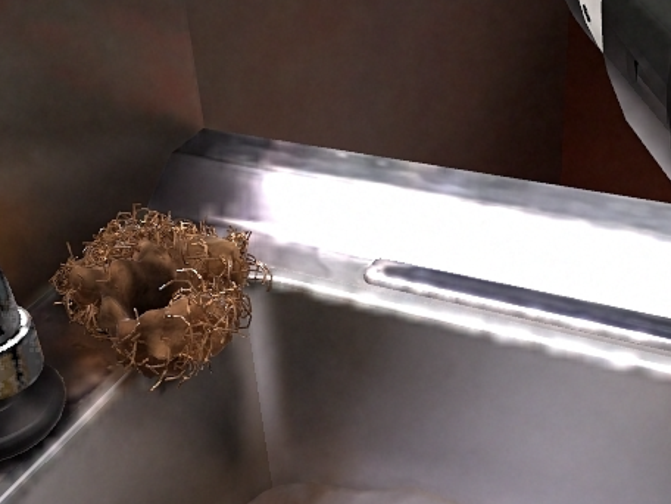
How much greater is the camera distance to the spot at pixel (x=598, y=93) than to the spot at pixel (x=314, y=177) in cm? Roughly is fine.
74
How much greater is the camera distance to the spot at pixel (x=330, y=30) than to the spot at pixel (x=125, y=280) in cm? Roughly is fine.
31
How much greater is the camera distance to the spot at pixel (x=453, y=96) than to the spot at pixel (x=49, y=329) in cm? Roughly is fine.
50
How far away from the viewer does the brown scourer @ (x=187, y=313) sit in cm? Roughly is fine.
34
Estimate depth: the spot at pixel (x=13, y=75). Use cm. Roughly is fine.
37
